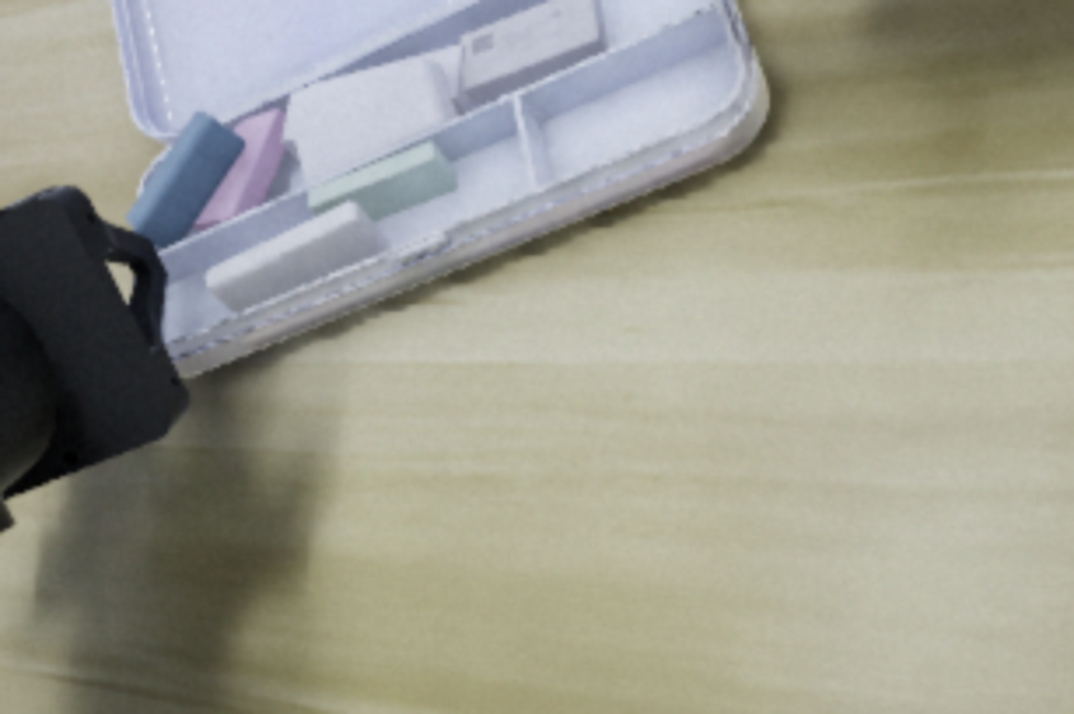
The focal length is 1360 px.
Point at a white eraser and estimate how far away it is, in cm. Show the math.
Pixel: (355, 124)
Edges: (301, 157), (447, 84)
Size in pixels = sqrt((447 - 301)^2 + (157 - 84)^2) = 163 px
True size ≈ 5.1 cm
Distance from the camera = focal length * true size / size in pixels = 1360 * 5.1 / 163 = 42.6 cm
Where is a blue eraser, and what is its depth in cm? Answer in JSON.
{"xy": [194, 162], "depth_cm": 43.3}
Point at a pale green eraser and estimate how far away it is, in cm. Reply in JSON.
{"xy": [393, 187], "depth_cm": 40.1}
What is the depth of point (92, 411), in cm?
33.4
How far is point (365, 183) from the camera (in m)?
0.400
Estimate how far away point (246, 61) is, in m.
0.480
